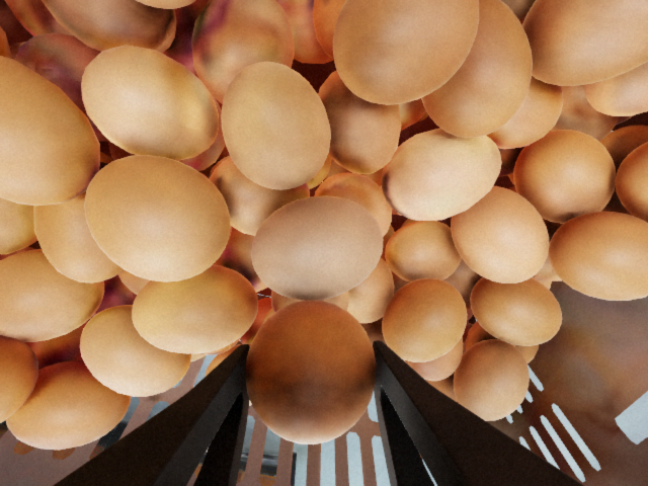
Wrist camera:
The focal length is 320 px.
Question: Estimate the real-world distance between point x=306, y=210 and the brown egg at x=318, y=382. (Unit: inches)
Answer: Approx. 2.3 inches

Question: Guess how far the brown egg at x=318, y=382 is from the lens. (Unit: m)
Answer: Approx. 0.079 meters

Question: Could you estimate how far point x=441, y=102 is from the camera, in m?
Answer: Approx. 0.118 meters

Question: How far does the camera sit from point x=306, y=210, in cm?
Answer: Approx. 11.4 centimeters

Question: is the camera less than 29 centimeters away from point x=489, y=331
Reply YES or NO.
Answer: YES

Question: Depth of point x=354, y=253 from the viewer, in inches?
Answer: Approx. 4.4 inches

